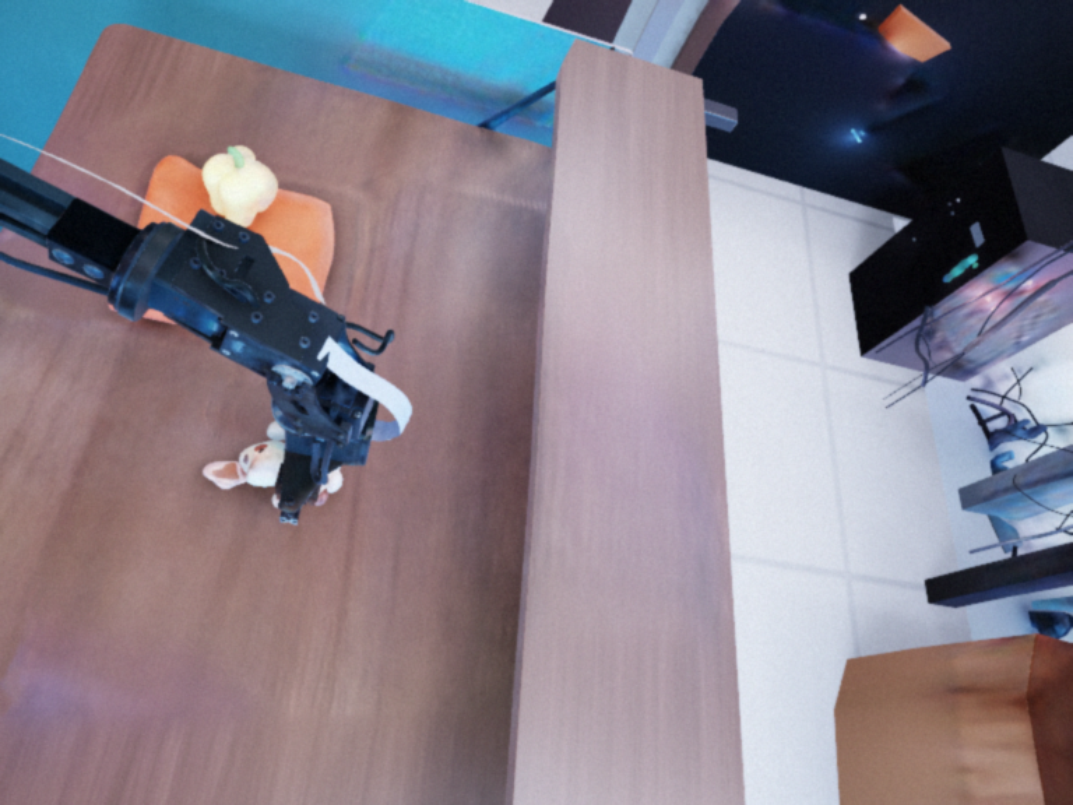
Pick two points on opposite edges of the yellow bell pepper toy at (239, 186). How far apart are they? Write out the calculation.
True size ≈ 5.6 cm
Endpoints: (210, 158), (263, 210)
Size in pixels = √((263 - 210)² + (210 - 158)²) = 74 px
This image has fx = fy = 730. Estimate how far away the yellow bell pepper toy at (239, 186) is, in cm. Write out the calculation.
Depth = focal length · true size / size in pixels = 730 · 5.6 / 74 = 55.2 cm
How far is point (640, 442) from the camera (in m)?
0.491
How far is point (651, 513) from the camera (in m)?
0.471
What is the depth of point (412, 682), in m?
0.507
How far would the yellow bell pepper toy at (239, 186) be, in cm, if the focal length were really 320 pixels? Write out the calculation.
Depth = focal length · true size / size in pixels = 320 · 5.6 / 74 = 24.2 cm
